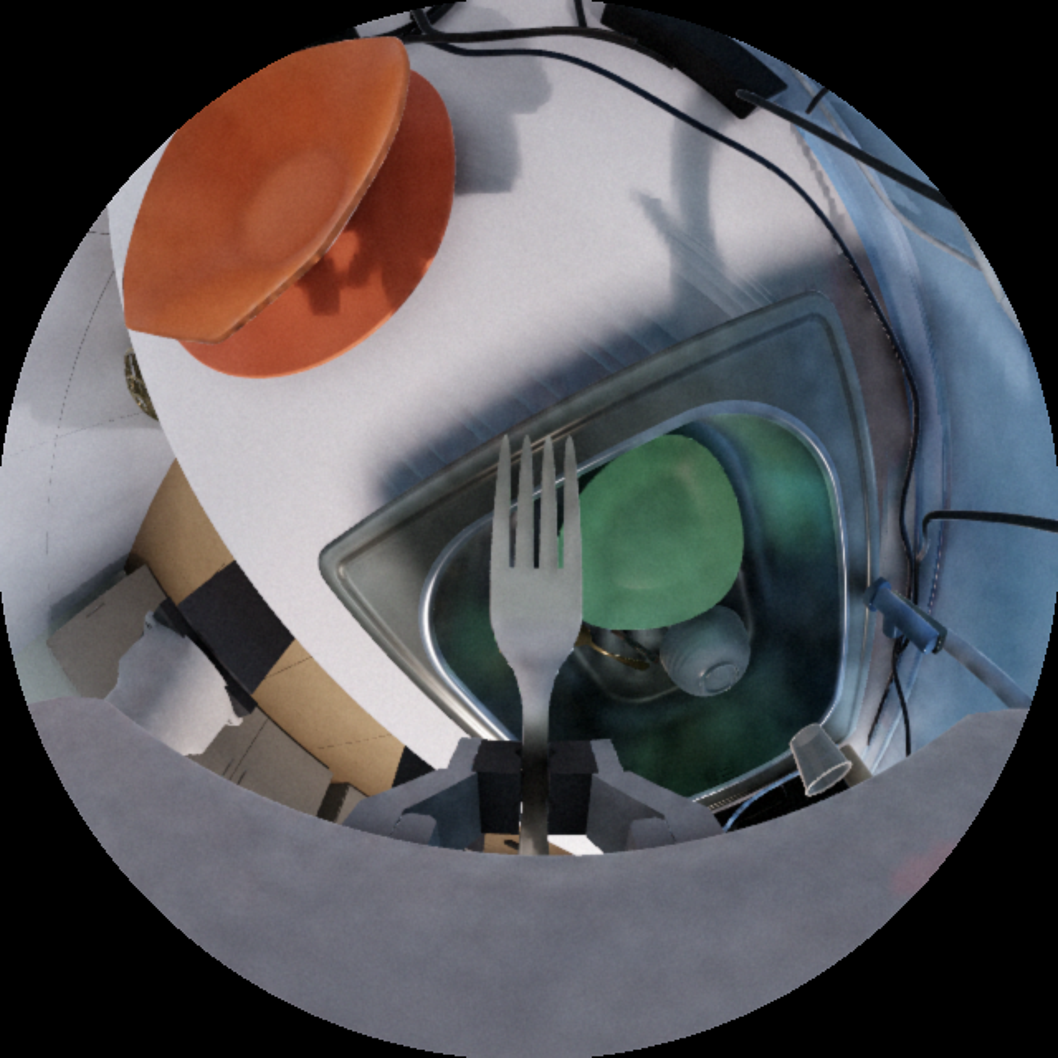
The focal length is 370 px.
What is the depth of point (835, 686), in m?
0.293
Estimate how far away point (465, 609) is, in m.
0.335
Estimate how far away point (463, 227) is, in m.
0.155
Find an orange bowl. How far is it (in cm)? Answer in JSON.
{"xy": [291, 212], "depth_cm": 12.5}
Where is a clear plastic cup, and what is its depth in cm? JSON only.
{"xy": [815, 761], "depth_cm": 26.6}
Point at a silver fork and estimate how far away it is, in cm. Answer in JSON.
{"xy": [544, 637], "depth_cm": 8.6}
